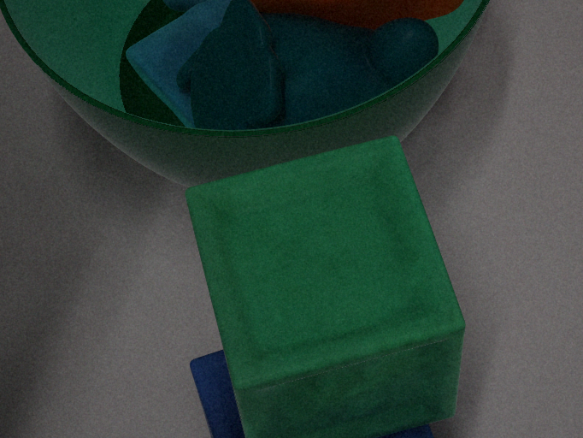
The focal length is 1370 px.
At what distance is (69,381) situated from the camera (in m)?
0.42

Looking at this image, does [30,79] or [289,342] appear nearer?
[289,342]

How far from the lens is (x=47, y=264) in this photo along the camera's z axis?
443 mm

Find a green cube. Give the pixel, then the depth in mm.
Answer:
(355,273), 316 mm

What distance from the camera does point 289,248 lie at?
0.32m

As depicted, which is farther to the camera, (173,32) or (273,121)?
(173,32)

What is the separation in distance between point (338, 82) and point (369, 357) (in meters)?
0.12

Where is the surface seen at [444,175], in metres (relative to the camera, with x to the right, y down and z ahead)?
(0.050, -0.014, 0.450)

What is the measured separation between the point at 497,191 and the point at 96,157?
0.13 meters

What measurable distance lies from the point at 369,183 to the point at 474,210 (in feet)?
0.40

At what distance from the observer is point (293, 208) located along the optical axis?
326 millimetres

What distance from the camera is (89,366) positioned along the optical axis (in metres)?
0.42

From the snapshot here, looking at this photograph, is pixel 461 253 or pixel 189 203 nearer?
pixel 189 203

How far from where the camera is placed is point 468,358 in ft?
1.37

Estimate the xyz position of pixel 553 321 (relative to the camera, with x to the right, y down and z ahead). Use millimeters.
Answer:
(80, 31, 421)

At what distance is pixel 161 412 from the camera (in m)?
0.41

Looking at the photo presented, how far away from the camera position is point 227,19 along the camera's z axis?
39.8 centimetres

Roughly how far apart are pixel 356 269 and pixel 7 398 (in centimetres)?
15.2
